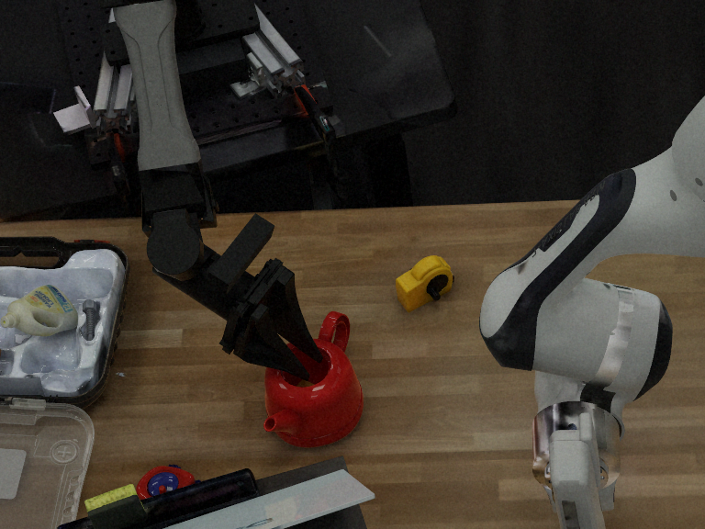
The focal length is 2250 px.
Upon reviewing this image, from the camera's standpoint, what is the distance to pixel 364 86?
2.86 metres

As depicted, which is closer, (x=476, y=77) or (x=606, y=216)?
(x=606, y=216)

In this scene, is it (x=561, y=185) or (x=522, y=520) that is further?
(x=561, y=185)

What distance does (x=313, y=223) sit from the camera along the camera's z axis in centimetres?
273.2

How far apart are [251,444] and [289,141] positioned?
0.46 metres

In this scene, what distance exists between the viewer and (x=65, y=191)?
2809 mm

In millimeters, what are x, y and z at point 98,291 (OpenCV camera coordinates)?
(-301, 32, 2672)

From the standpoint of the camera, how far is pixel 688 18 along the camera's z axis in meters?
3.88

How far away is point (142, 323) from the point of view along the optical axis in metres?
2.67

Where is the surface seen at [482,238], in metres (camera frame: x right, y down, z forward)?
(0.155, -0.031, 2.687)

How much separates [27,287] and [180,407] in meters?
0.26

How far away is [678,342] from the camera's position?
255.9cm

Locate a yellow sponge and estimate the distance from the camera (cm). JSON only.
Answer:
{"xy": [101, 514], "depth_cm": 220.7}

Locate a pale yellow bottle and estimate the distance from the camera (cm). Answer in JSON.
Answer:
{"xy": [64, 318], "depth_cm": 261.8}

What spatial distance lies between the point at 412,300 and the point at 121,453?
379mm

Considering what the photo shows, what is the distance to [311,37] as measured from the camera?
9.608ft

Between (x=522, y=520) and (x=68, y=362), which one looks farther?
(x=68, y=362)

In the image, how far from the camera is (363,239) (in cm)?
270.8

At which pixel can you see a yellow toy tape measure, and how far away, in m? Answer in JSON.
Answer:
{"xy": [423, 279], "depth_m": 2.602}

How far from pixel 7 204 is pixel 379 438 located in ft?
1.97
